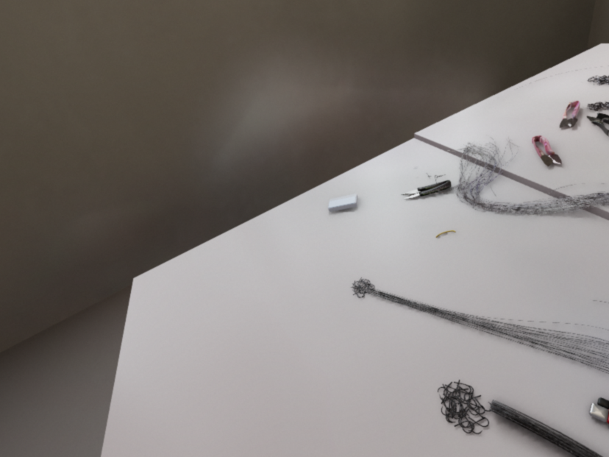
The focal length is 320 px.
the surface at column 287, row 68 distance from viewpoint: 6.3 ft
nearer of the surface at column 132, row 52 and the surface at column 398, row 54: the surface at column 132, row 52
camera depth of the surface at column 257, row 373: 1.4 ft
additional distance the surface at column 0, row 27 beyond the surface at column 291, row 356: 3.4 ft
